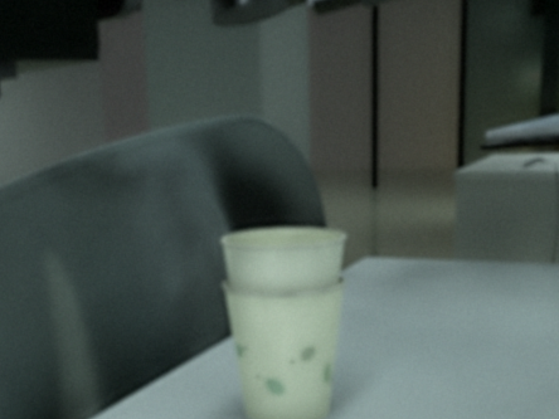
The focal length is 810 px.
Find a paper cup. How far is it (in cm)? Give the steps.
Location: (285, 336)
Edges: (235, 352), (336, 350)
Apparent size = sqrt((336 - 235)^2 + (352 - 350)^2) = 101 px
Real size: about 6.0 cm
Depth = focal length * real size / apparent size = 810 * 6.0 / 101 = 48.1 cm
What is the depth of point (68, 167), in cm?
58.9
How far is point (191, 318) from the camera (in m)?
0.699
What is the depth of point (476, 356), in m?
0.597
